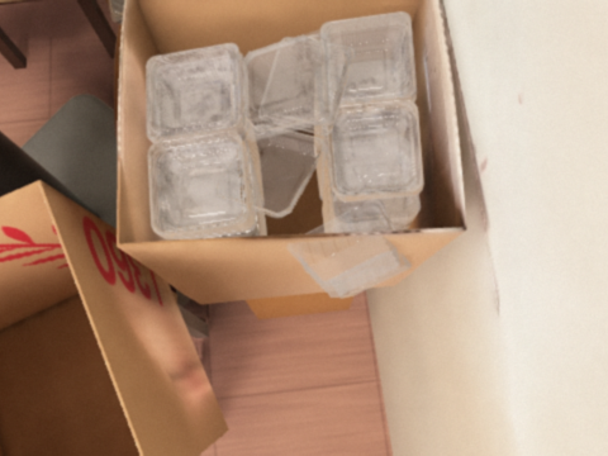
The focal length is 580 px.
**Would you say the spot at pixel (113, 298) is behind the spot at pixel (280, 274), depth-wise, from the camera's view?**
no

**Is the clear container at (272, 107) farther from the camera than the spot at pixel (4, 38), or is it the other way around?**
The spot at pixel (4, 38) lies farther out.

**How far away from the viewer does the spot at pixel (27, 143) sit? [meters]**
The depth is 1.515 m.

**From where this photo was taken, how far away is the spot at pixel (252, 247)? [meters]**
Roughly 0.559 m.

**What distance is the spot at pixel (426, 133) from the camera at? [meters]**
The spot at pixel (426, 133) sits about 0.662 m away.

